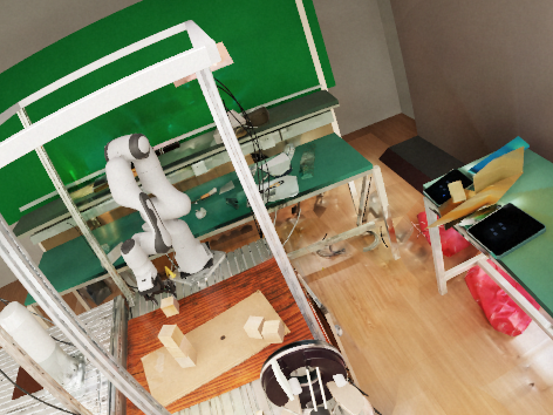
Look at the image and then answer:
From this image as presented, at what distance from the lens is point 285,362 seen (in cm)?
109.6

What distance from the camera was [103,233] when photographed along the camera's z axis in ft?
9.044

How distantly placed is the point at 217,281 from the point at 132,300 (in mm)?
453

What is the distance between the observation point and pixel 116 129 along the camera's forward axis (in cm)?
257.4

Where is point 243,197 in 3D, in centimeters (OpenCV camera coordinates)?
(-19.8, -5.8, 250.3)

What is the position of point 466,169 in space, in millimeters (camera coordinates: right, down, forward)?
(943, -188, 1951)

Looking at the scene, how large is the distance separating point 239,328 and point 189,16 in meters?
1.806

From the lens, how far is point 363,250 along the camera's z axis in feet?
9.313

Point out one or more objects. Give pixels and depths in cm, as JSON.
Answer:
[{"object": "open carton", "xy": [496, 171], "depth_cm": 176.4}]

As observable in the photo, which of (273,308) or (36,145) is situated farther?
(273,308)

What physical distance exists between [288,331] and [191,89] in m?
1.687

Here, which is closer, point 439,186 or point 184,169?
point 439,186

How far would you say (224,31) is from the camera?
241.9 centimetres

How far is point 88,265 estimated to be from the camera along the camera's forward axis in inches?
96.89

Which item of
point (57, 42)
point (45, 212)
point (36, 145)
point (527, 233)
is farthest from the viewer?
point (45, 212)

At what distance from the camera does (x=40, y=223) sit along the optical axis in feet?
8.112

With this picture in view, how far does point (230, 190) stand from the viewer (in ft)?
8.656

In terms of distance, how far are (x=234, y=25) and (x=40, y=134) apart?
2.136 m
